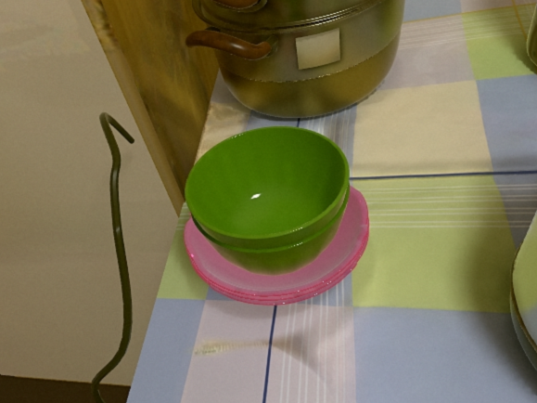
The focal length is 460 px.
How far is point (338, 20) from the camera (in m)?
0.506
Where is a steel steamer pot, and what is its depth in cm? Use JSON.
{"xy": [359, 37], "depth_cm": 53.3}
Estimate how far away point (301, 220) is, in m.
0.464
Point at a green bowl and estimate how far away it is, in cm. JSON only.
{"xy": [254, 169], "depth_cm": 49.0}
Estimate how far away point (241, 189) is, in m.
0.493
